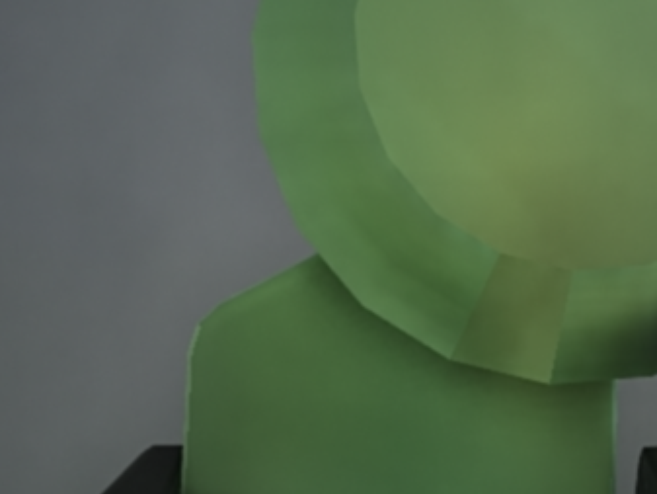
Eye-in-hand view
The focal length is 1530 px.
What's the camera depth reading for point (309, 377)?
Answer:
The range from the camera to point (309, 377) is 0.105 m.
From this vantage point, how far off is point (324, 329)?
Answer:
The estimated depth of point (324, 329) from the camera is 0.105 m.
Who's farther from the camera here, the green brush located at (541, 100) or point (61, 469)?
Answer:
Of the two, the green brush located at (541, 100) and point (61, 469), the farther is point (61, 469).
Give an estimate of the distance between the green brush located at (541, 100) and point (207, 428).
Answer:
The vector from the green brush located at (541, 100) to point (207, 428) has a length of 0.033 m.
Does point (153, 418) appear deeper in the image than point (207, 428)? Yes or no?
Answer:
Yes
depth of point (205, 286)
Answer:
Seen from the camera, point (205, 286) lies at a depth of 0.171 m.
